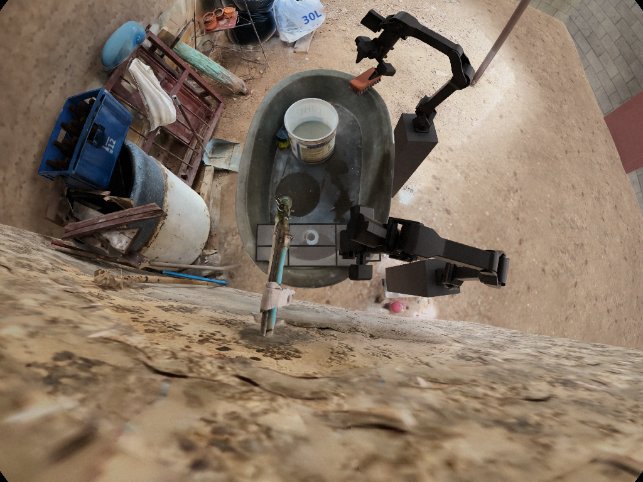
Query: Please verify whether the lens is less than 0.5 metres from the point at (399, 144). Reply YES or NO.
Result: NO
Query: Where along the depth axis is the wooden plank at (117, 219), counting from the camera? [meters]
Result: I'd say 0.79 metres.
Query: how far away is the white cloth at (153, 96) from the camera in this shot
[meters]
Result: Depth: 1.23 metres.
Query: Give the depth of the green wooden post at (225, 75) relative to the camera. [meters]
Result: Its depth is about 1.80 metres.
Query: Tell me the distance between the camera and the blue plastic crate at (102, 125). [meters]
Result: 0.81 metres from the camera.
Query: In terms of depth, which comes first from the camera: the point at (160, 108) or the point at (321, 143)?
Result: The point at (321, 143) is closer to the camera.
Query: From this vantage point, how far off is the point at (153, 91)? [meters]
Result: Roughly 1.22 metres.
